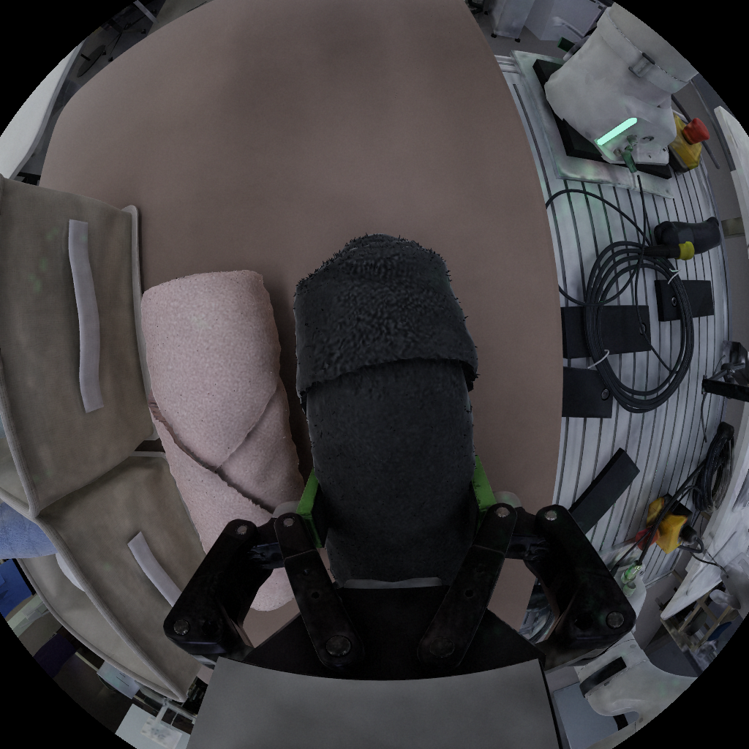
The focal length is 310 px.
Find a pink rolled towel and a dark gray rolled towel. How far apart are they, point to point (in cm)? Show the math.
Pink rolled towel: at (251, 466), depth ≈ 15.3 cm
Dark gray rolled towel: at (390, 404), depth ≈ 10.0 cm
Offset in the image plane ≈ 8.3 cm
Depth offset = 15.3 - 10.0 = 5.3 cm
Total distance = √(offset in the image plane² + depth offset²) = √(8.3² + 5.3²) = 9.8 cm
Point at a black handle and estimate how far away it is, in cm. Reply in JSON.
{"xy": [680, 238], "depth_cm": 24.3}
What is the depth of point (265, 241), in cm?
19.0
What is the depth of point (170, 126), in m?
0.172
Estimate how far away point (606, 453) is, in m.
0.343
